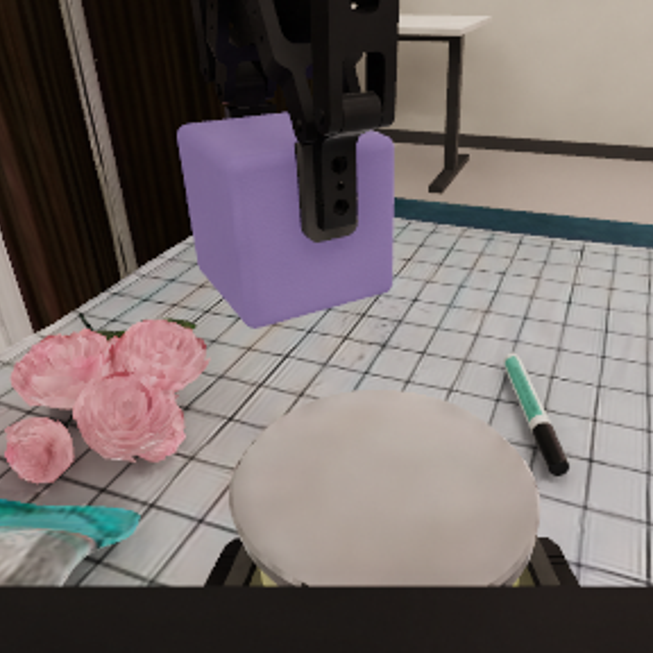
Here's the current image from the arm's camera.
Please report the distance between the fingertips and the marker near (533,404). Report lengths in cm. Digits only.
29.5

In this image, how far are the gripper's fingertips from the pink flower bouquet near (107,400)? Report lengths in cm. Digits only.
26.5

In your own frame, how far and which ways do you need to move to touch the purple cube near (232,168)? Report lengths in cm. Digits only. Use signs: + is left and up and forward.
5.5, 11.9, 4.2

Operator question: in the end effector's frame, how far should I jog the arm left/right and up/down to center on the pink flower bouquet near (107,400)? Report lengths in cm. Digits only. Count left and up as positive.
17.7, -1.2

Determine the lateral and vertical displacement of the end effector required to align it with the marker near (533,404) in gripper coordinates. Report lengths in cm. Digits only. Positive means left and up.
-11.1, -3.7

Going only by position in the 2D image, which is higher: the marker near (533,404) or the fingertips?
the marker near (533,404)

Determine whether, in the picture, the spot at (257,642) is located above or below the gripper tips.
below

